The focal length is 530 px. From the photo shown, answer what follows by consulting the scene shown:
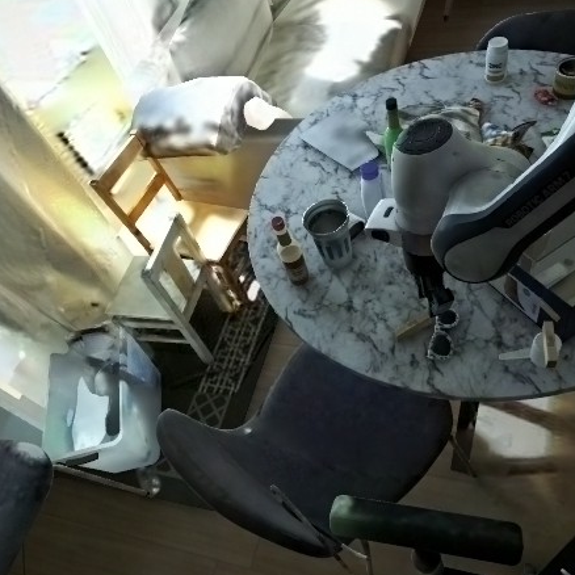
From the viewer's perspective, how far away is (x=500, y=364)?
895 millimetres

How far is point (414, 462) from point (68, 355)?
1.344 m

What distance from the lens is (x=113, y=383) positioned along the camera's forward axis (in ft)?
5.993

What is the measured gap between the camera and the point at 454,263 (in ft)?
1.959

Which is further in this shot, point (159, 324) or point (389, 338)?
point (159, 324)

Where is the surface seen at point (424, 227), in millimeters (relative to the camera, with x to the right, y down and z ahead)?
(184, -80, 701)

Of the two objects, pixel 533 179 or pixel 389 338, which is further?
pixel 389 338

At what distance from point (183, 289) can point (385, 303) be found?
35.92 inches

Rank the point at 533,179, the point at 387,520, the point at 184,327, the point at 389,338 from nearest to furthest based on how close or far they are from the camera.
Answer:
the point at 387,520 < the point at 533,179 < the point at 389,338 < the point at 184,327

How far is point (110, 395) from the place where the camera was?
181.0 centimetres

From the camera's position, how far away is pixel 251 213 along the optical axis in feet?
4.255

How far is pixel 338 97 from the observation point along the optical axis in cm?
149.1

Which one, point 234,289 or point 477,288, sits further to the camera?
point 234,289

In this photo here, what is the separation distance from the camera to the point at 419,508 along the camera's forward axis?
467mm

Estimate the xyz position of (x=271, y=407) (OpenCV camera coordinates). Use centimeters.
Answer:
(-4.0, 29.8, 128.9)

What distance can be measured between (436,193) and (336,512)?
0.399 meters

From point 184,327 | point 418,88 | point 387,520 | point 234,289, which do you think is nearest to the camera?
point 387,520

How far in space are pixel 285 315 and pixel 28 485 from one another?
810 millimetres

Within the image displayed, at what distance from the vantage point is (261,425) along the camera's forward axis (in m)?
1.259

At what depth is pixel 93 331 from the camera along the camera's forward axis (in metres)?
1.894

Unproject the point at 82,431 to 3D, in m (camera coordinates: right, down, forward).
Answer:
(-0.674, 0.476, 1.763)

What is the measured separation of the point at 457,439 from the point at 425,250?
0.956 meters

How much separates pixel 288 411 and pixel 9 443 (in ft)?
2.452
